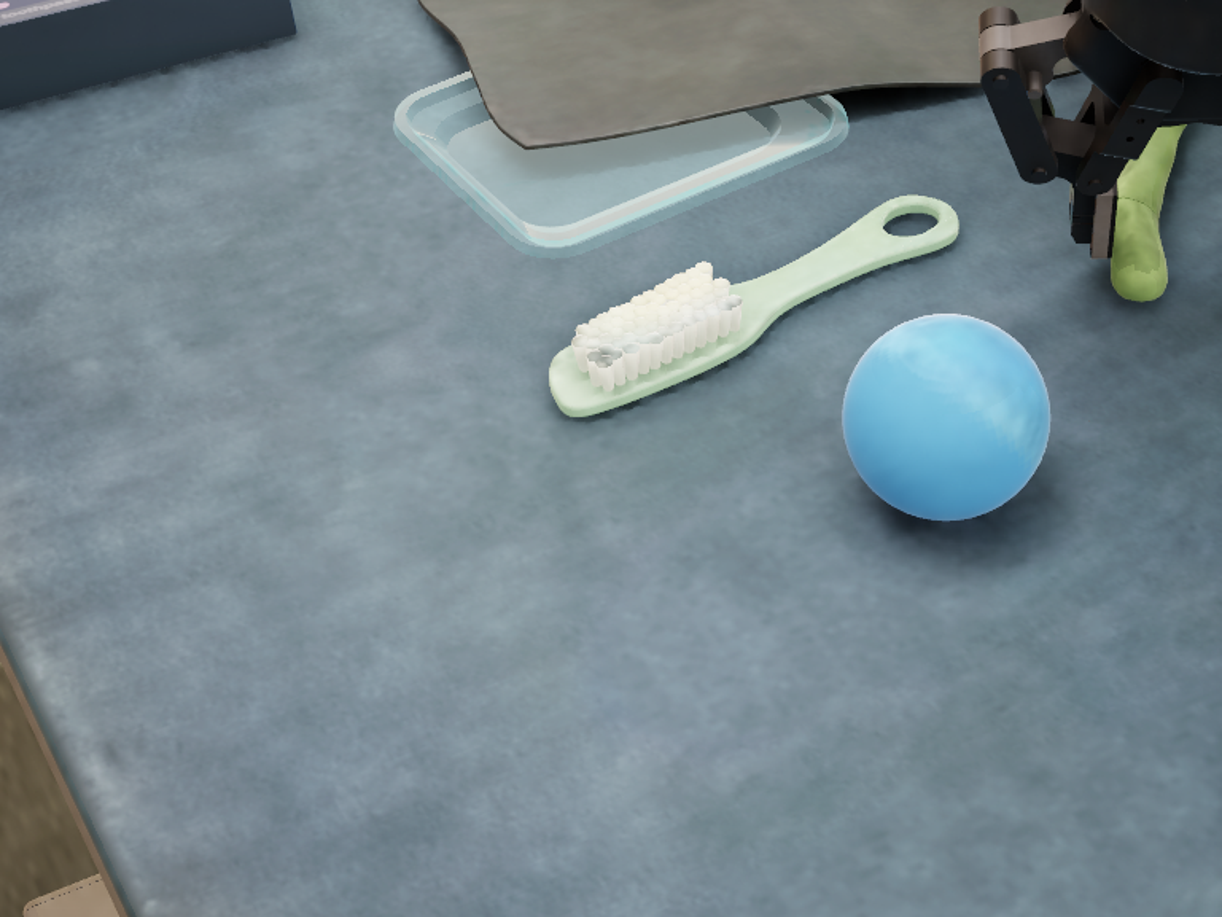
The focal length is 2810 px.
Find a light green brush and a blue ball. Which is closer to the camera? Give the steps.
Light green brush: at (683, 336), depth: about 90.8 cm
Blue ball: at (969, 408), depth: about 81.7 cm
Comparison: 81.7 < 90.8
Closer: blue ball
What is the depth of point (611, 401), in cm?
90.2
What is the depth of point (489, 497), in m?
0.878
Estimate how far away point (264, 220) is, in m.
0.990
